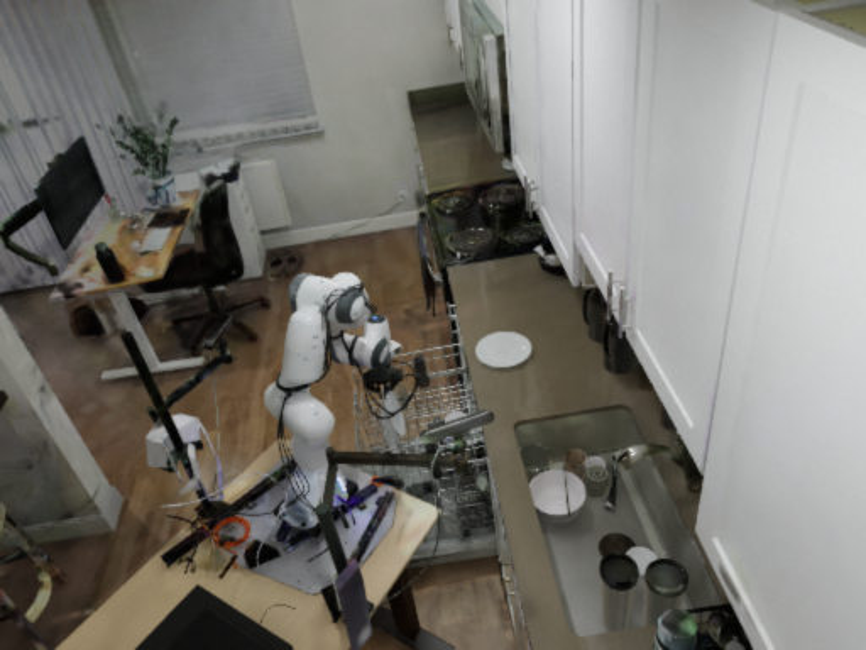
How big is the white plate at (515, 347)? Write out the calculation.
Actual size ≈ 19.8 cm
Edge pixels: (475, 349), (530, 349)
Size in pixels = 530 - 475 = 55 px
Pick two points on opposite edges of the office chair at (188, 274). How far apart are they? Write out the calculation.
Actual size ≈ 59.4 cm
Edge pixels: (143, 291), (241, 256)
Size in pixels = sqrt((241 - 143)^2 + (291 - 256)^2) = 104 px
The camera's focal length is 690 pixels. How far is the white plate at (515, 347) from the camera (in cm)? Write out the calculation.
Depth = focal length * actual size / size in pixels = 690 * 19.8 / 55 = 248.4 cm
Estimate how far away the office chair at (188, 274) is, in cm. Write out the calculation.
Depth = focal length * actual size / size in pixels = 690 * 59.4 / 104 = 394.1 cm
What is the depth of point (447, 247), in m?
3.128
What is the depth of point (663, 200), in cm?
119.4
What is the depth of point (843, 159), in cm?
69.6
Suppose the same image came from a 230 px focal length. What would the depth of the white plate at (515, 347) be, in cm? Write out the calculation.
Depth = focal length * actual size / size in pixels = 230 * 19.8 / 55 = 82.8 cm
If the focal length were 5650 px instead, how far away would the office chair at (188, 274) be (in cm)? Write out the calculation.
Depth = focal length * actual size / size in pixels = 5650 * 59.4 / 104 = 3227.0 cm
